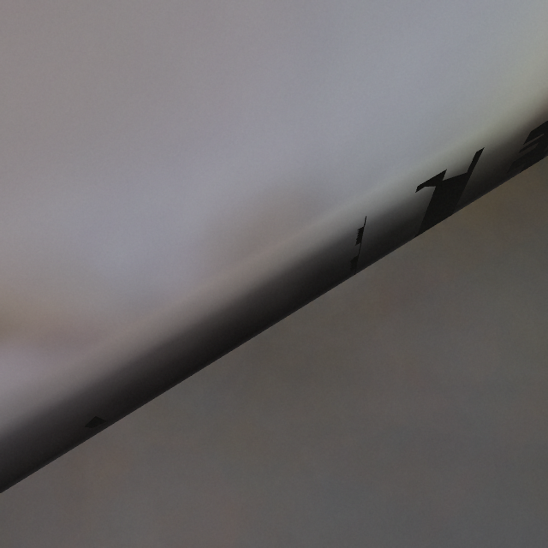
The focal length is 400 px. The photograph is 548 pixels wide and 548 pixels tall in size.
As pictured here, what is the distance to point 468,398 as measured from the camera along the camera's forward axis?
215 millimetres

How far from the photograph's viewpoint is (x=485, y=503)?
19.0cm

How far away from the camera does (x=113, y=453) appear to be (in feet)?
0.70

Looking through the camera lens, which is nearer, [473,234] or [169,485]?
[169,485]

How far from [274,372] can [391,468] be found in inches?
3.05

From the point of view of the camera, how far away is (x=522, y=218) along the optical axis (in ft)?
0.89

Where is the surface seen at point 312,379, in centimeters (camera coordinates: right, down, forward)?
(2.2, 6.0, 22.6)

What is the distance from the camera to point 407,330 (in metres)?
0.24

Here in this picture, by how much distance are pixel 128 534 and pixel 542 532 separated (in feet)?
0.64

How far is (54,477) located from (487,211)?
0.31 m

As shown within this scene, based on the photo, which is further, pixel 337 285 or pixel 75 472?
pixel 337 285

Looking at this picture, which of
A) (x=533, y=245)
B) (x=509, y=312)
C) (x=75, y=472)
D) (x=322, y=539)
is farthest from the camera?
(x=533, y=245)

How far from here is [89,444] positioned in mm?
217

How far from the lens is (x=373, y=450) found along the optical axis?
8.08 inches

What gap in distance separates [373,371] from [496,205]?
5.99 inches

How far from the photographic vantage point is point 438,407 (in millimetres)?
214

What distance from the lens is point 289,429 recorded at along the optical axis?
21.4cm

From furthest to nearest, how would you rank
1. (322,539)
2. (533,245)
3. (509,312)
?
(533,245) > (509,312) > (322,539)

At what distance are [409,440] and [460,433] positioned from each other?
2.6cm

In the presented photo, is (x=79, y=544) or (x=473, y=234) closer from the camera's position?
(x=79, y=544)

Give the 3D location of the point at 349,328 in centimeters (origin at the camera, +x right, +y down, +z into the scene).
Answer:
(4.6, 3.3, 24.0)

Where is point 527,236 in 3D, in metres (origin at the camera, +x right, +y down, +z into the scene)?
(0.167, -0.025, 0.264)

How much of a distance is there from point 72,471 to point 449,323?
225 mm
